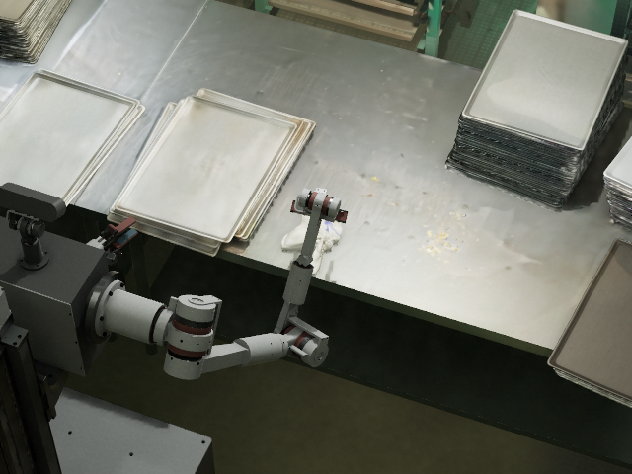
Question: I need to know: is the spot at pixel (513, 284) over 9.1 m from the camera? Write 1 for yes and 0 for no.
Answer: 0

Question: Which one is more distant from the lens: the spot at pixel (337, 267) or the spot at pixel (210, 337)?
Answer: The spot at pixel (337, 267)

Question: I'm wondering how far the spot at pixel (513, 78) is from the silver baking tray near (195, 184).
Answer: 0.92 m

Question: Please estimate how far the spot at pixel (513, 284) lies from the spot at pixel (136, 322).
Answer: 1.06 m

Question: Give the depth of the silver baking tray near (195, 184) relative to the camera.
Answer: 3.96 m

